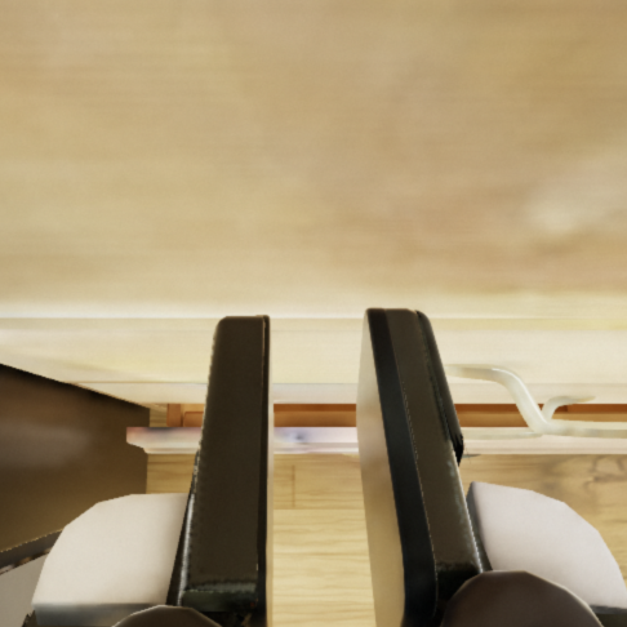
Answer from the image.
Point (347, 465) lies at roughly eighty-three centimetres from the camera.
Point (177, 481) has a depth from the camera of eighty-two centimetres.
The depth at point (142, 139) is six centimetres.
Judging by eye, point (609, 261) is ten centimetres from the camera.
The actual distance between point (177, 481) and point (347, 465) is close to twenty-three centimetres.
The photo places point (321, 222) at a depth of eight centimetres.
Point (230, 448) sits six centimetres from the camera.
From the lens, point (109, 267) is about ten centimetres away.
